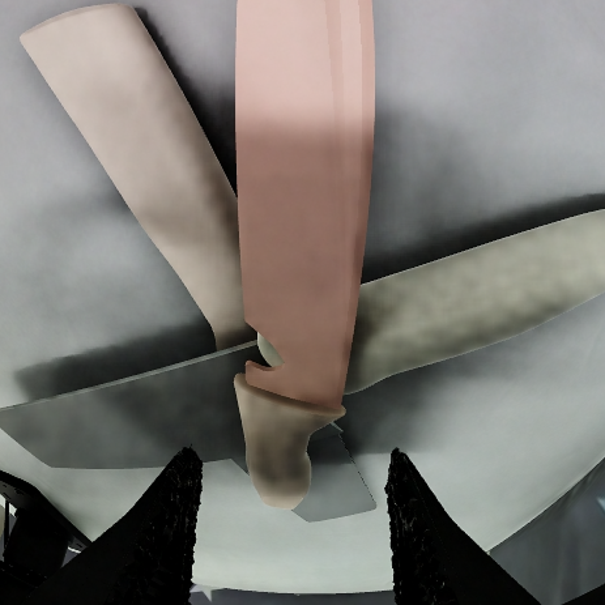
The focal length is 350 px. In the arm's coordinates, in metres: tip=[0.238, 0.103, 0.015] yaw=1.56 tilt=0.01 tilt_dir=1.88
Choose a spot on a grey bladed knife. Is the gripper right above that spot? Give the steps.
Grey bladed knife: at (144, 116)
Spot straight below the gripper: (292, 443)
Offset right in the image ≈ -0.027 m
Offset up in the image ≈ 0.104 m
Image right, in the arm's axes = (cos(yaw), sin(yaw)) = (cos(1.56), sin(1.56)) = (0.011, 1.000)
Image up, in the arm's axes = (-sin(yaw), cos(yaw)) = (-1.000, 0.011)
Move = offset right × image right + offset up × image up = -0.027 × (0.011, 1.000) + 0.104 × (-1.000, 0.011) = (-0.104, -0.026) m
Goal = tip + move = (0.238, 0.103) + (-0.104, -0.026) = (0.134, 0.077) m
Length of the move = √((-0.104)² + (-0.026)²) = 0.107 m
Lined up (within 0.02 m)? 0.107 ≥ 0.02, so no
